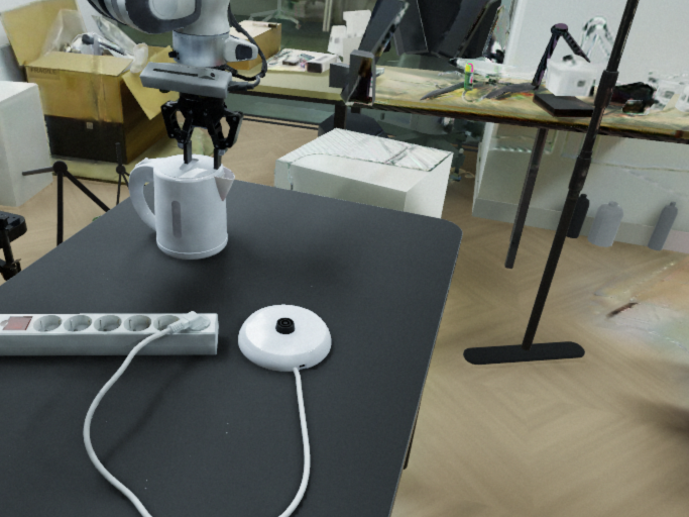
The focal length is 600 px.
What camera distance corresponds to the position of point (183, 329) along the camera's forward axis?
2.697ft

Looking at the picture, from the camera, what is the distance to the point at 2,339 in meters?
0.780

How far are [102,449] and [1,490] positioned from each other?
11.2cm

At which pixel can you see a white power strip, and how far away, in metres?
(51, 331), 0.789 metres

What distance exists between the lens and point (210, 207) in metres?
1.027

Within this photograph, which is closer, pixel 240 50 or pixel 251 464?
pixel 251 464

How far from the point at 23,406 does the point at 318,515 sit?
0.399m

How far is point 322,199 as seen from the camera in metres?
1.321

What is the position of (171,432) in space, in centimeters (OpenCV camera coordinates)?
(-21.3, 21.4, 71.4)

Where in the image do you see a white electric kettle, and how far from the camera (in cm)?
(195, 189), 99.4 cm

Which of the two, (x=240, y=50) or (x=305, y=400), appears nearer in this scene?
(x=305, y=400)

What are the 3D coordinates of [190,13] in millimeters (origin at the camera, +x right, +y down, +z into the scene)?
(-219, -345, 824)

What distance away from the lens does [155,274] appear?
100.8cm

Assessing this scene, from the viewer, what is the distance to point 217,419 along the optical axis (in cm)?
74.1

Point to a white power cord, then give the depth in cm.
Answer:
(131,354), 72.4 cm

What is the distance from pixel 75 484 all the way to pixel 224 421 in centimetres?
18.6

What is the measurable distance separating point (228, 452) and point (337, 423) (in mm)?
143

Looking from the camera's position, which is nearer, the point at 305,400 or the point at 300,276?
the point at 305,400

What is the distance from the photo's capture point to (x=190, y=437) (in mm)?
711

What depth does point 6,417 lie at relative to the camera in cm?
70.4
